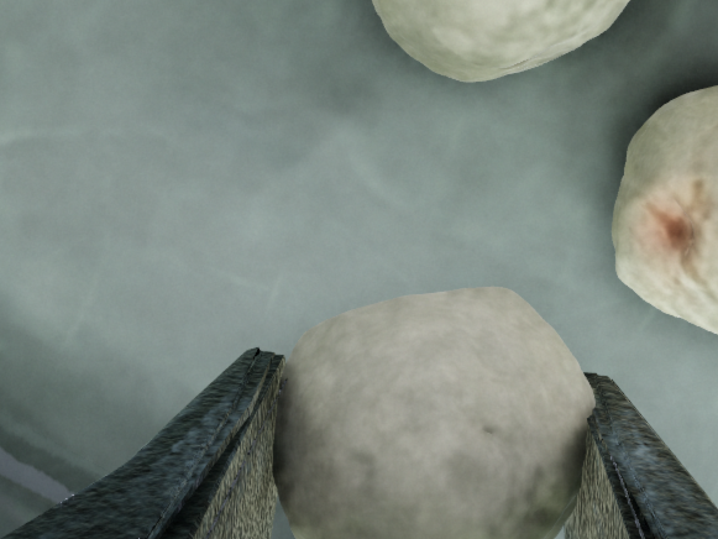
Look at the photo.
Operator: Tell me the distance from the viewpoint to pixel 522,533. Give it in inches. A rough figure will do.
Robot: 5 in
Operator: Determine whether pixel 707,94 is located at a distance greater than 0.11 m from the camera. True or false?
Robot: True
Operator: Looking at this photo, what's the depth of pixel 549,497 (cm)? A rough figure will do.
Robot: 13 cm
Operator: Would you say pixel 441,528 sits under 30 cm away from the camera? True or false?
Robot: True
